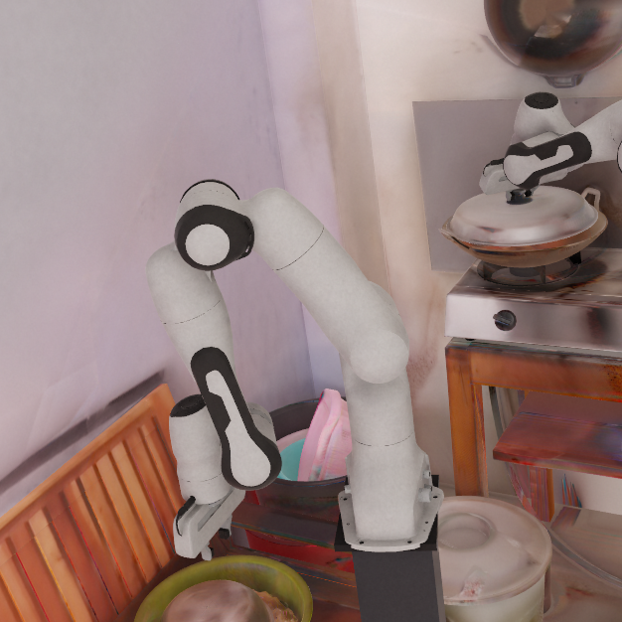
The estimated depth of the dark wok at (579,20) from the camera is 2.25 m.
The metal lid at (513,226) appears at a camera distance of 2.30 m.
Subtracting the depth of the spot at pixel (219,601) from that of the spot at pixel (247,531) gives 0.38 m.
The depth at the spot at pixel (335,450) is 2.37 m.
Comparing the steel bowl at (232,612) with the spot at pixel (592,46), the nearer to the camera is the steel bowl at (232,612).
Weighing the spot at pixel (378,560) against the spot at pixel (606,263) for camera distance, the nearer is the spot at pixel (378,560).
